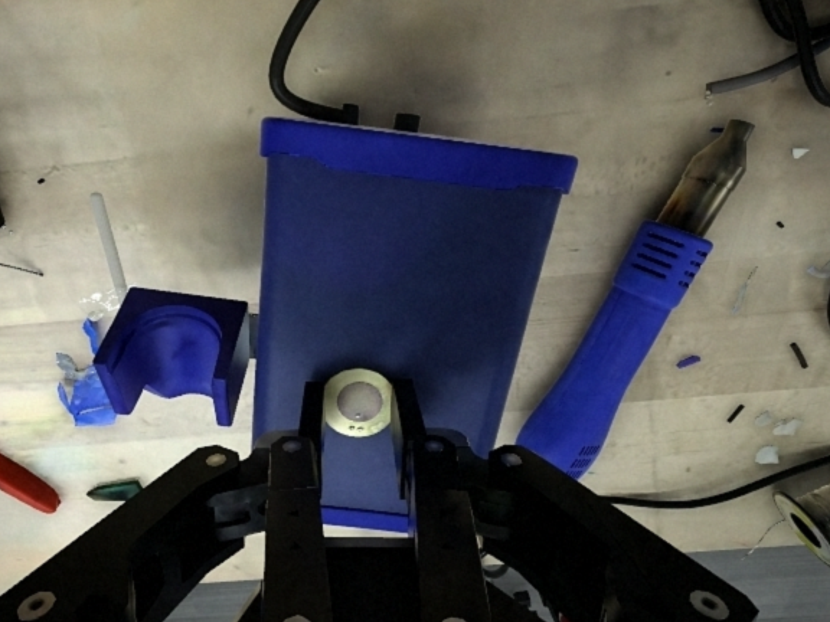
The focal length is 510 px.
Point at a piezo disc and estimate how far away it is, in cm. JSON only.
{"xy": [365, 395], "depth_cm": 17.8}
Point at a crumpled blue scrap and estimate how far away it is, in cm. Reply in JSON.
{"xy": [84, 398], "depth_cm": 33.3}
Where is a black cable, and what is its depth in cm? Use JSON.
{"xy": [788, 471], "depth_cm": 34.5}
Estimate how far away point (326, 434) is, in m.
0.188
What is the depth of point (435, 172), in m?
0.152
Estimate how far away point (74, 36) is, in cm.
26.4
